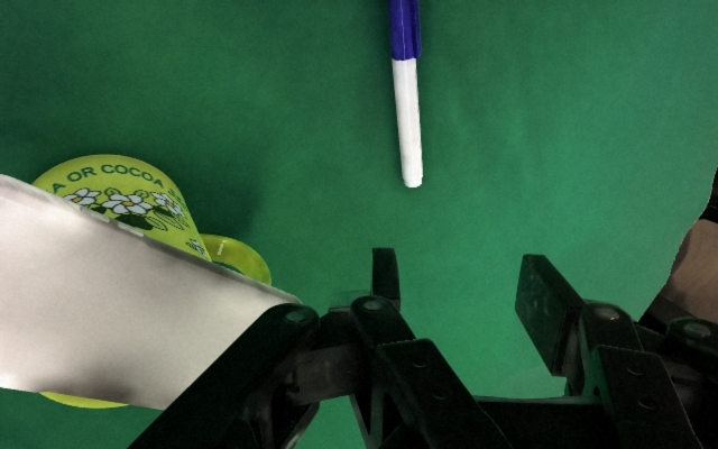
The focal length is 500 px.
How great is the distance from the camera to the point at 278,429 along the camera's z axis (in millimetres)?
110

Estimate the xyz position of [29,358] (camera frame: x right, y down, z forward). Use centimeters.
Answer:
(-11.9, 4.9, 18.0)

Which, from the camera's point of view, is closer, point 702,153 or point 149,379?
point 149,379

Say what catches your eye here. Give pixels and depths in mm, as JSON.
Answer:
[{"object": "white marker", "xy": [412, 163], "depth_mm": 346}]

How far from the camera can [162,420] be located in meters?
0.08

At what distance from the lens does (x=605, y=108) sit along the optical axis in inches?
17.39

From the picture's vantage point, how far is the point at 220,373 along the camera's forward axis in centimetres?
9.6

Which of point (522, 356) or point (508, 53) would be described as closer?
point (508, 53)

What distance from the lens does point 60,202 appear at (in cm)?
16.3

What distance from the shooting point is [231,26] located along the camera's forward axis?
0.839ft

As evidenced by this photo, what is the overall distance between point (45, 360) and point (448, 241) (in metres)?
0.31

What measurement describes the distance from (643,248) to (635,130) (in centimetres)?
16.6

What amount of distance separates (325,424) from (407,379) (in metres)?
0.42

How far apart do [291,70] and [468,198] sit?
0.19 metres

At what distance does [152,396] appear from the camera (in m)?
0.22

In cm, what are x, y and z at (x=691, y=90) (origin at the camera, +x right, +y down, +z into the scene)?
(33.2, -13.4, 49.7)

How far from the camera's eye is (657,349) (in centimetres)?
11.7

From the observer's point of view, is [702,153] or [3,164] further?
[702,153]
